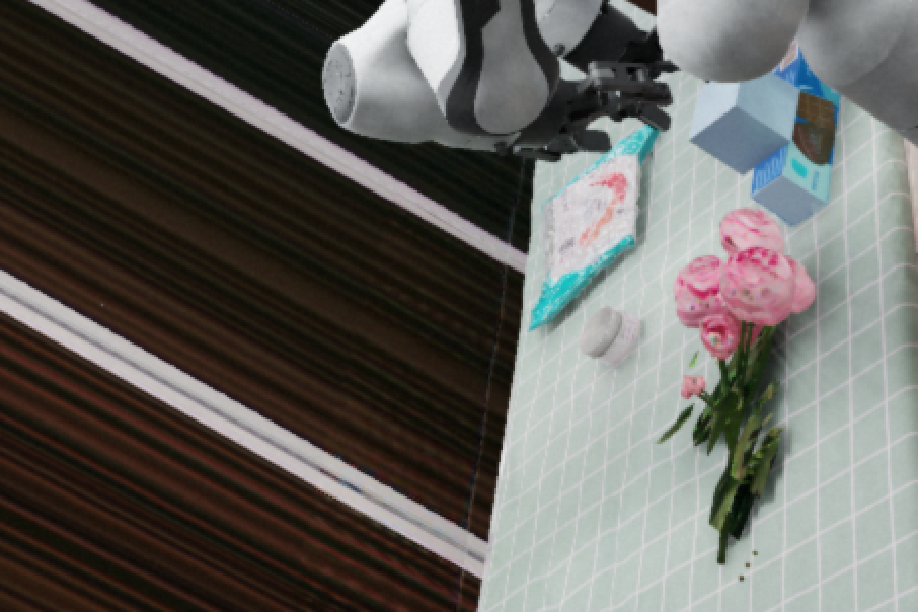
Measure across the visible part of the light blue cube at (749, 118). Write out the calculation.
Actual size: about 11.1 cm
Edges: (701, 89), (789, 143)
Size in pixels = sqrt((789 - 701)^2 + (143 - 89)^2) = 103 px
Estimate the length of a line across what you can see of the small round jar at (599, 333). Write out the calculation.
Actual size: about 6.2 cm
Edges: (588, 356), (612, 308)
Size in pixels = sqrt((612 - 588)^2 + (356 - 308)^2) = 54 px
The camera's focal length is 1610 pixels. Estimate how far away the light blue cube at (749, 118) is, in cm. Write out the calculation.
Distance = focal length * actual size / size in pixels = 1610 * 11.1 / 103 = 173.5 cm
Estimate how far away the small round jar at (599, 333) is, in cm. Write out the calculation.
Distance = focal length * actual size / size in pixels = 1610 * 6.2 / 54 = 184.9 cm
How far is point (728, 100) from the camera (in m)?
1.61
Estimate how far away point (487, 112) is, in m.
1.27
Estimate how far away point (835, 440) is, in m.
1.39
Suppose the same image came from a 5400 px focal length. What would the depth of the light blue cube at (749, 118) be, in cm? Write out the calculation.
Distance = focal length * actual size / size in pixels = 5400 * 11.1 / 103 = 581.9 cm
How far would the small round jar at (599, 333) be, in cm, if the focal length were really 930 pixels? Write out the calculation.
Distance = focal length * actual size / size in pixels = 930 * 6.2 / 54 = 106.8 cm
